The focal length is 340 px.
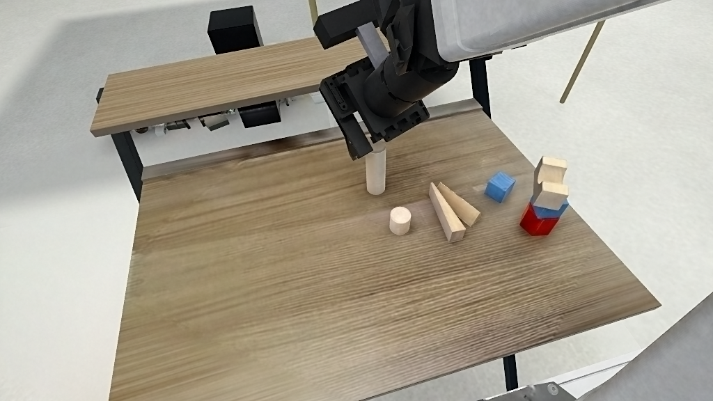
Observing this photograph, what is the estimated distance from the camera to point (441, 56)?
22.2cm

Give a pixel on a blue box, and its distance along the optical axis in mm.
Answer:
(497, 193), 500 mm

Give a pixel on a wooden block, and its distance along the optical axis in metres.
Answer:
(546, 168), 0.425 metres

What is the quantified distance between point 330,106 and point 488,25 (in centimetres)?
24.9

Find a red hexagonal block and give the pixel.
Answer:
(547,224)

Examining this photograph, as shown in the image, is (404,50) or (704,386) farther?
(404,50)

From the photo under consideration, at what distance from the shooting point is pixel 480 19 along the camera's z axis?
7.21 inches

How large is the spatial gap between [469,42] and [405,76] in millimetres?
120

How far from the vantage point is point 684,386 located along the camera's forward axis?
0.129 m

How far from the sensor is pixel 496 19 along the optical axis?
17.3 centimetres

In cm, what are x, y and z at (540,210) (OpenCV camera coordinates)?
(23.6, 1.3, 43.2)

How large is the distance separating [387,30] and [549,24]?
144 mm

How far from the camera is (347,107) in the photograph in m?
0.403

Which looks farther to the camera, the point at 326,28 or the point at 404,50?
the point at 326,28

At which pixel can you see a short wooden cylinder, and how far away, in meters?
(403, 219), 0.463 meters

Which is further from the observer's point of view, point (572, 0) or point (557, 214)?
point (557, 214)

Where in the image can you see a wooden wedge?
(449, 218)

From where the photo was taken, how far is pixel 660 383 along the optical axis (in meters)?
0.139

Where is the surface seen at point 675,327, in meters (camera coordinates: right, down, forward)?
(0.123, 0.049, 0.130)

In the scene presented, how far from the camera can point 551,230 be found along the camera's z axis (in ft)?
1.511

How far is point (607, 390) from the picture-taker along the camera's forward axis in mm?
170

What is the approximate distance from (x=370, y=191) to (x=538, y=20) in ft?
1.285
